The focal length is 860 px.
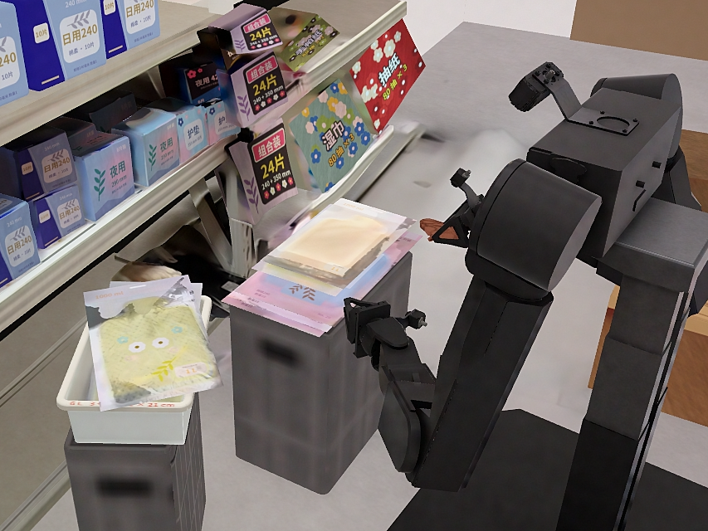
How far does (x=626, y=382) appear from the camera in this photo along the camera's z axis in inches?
46.08

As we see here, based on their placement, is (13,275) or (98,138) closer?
(13,275)

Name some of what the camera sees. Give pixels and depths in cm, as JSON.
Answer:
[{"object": "cream packet", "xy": [339, 256], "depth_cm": 173.5}, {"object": "yellow-green packet", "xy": [135, 320], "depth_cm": 148.5}]

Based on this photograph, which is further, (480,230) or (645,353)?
(645,353)

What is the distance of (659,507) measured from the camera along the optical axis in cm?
156.7

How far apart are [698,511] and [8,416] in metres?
1.35

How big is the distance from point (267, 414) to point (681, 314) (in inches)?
36.99

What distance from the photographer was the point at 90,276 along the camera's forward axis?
219.9 cm

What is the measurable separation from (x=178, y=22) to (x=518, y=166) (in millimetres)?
1038

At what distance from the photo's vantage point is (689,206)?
1361 millimetres

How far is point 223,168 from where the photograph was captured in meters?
2.00

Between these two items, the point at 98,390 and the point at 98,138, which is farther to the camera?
the point at 98,138

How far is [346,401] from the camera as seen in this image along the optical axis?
1.82m

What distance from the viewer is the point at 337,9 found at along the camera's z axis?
9.207ft

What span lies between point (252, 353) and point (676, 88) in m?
0.95

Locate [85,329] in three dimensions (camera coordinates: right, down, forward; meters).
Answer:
(-0.465, 0.111, 1.482)

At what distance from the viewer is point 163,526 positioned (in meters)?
1.47

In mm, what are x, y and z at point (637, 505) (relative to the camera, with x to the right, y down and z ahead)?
(508, 432, 1568)
